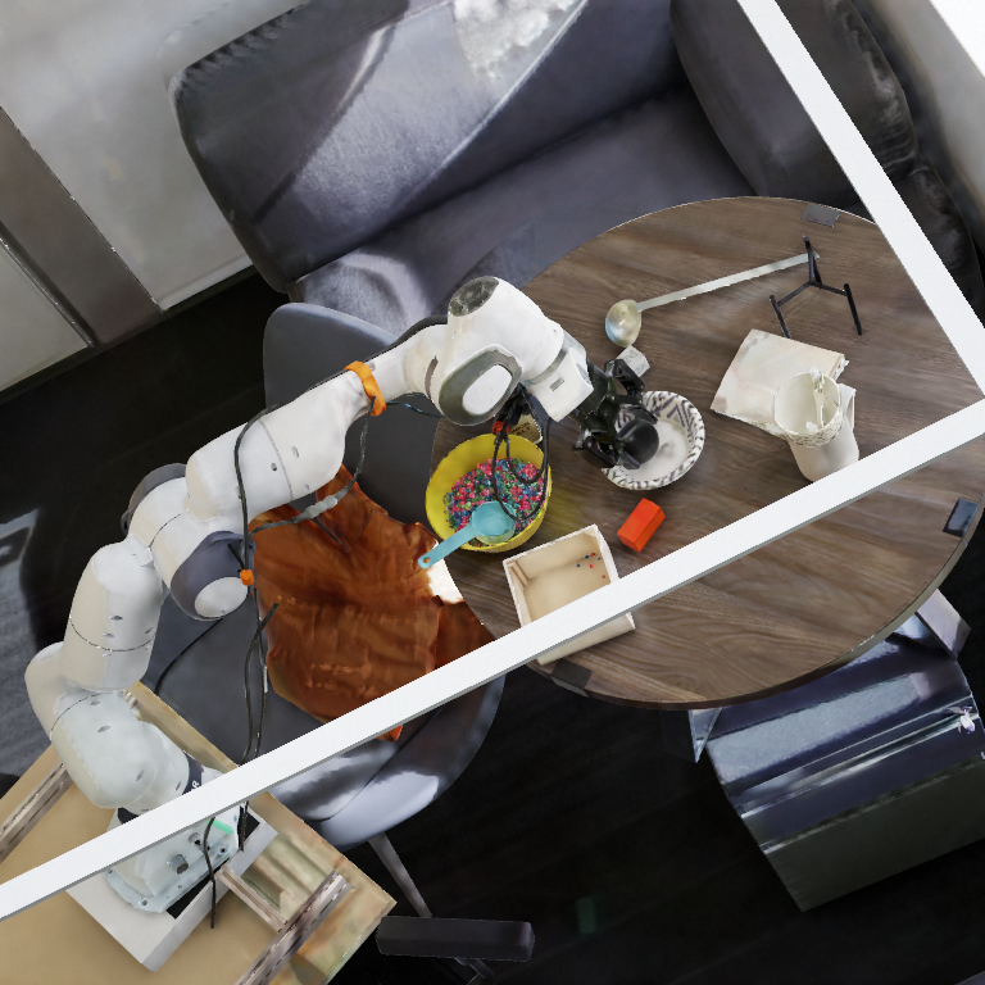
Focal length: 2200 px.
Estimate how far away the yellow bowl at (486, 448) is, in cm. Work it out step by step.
Physical size ≈ 14.3 cm
Opposite edges: (431, 527), (477, 436)
Apparent size = √((477 − 431)² + (527 − 436)²) = 102 px
Distance from the camera = focal length × physical size ÷ apparent size = 2200 × 14.3 ÷ 102 = 308.4 cm
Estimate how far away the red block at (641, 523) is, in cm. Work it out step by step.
Physical size ≈ 6.4 cm
Opposite edges: (626, 545), (655, 505)
Apparent size = √((655 − 626)² + (545 − 505)²) = 49 px
Distance from the camera = focal length × physical size ÷ apparent size = 2200 × 6.4 ÷ 49 = 287.3 cm
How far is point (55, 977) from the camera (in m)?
3.16
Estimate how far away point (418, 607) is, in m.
3.48
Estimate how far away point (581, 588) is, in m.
2.85
